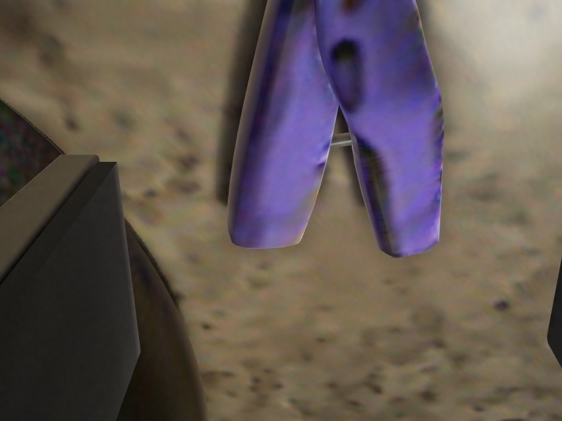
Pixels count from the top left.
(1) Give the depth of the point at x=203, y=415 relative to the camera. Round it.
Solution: About 15 cm from the camera.
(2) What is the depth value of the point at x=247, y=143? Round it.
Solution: Close to 11 cm.
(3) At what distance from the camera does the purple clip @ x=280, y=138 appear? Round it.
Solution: Its depth is about 10 cm.
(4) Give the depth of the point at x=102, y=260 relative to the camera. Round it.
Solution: Depth: 6 cm.
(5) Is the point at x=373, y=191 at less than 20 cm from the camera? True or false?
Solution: True
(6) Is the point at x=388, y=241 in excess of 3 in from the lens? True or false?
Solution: True
